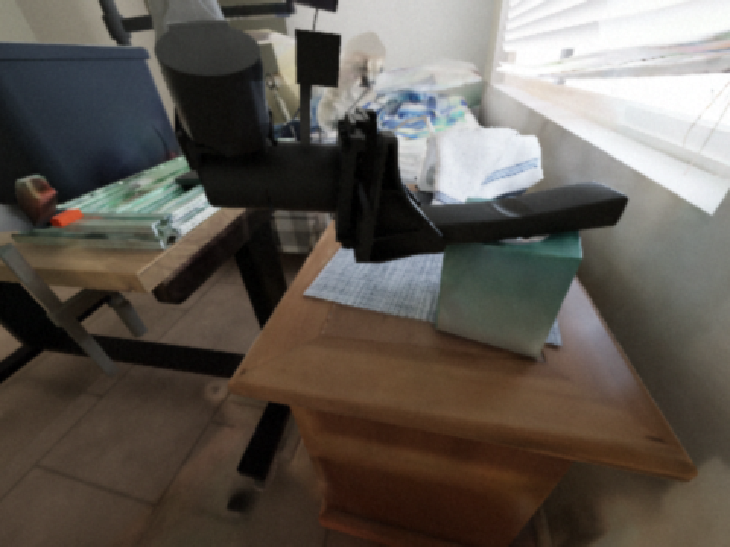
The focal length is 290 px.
Which one's nearer, the teal tissue box at (528, 292) or the white towel at (501, 172)? Answer: The teal tissue box.
For this image, determine the depth of the dark grey bar at (475, 228). Report lengths in centimeters. Answer: Estimated at 27.1 cm.
Which is nearer to us in this shot, pixel (534, 538) or pixel (236, 35)? Answer: The nearer one is pixel (236, 35).
Estimate the camera's range to pixel (411, 486). Report lengths in centimeters. Answer: Looks like 47.5 cm.
